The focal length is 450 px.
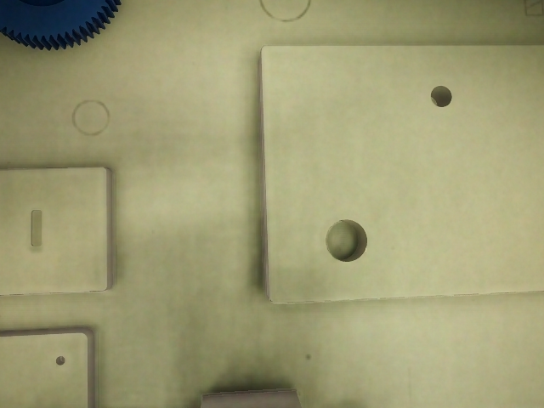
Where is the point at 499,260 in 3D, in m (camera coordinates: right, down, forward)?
(0.094, 0.023, 0.187)

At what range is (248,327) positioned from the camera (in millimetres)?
190

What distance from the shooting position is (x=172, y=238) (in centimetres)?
19.1

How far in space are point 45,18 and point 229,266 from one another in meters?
0.127

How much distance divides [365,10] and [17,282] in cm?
18.7

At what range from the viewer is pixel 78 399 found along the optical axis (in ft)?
0.573

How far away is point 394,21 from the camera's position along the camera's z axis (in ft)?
0.675

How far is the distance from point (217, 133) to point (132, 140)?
3.6 centimetres

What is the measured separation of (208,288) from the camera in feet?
0.624

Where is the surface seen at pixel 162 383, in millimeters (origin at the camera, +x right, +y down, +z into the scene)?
(-45, 74, 186)

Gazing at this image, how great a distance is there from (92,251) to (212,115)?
75mm

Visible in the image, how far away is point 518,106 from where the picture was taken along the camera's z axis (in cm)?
19.2

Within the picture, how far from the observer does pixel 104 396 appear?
184 millimetres

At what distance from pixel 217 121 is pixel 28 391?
130 millimetres

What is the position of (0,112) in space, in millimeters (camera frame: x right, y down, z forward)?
(-114, -38, 189)

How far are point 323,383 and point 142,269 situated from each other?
0.090 meters

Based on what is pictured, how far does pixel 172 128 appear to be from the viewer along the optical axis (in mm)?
194

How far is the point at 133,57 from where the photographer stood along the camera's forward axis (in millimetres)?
195
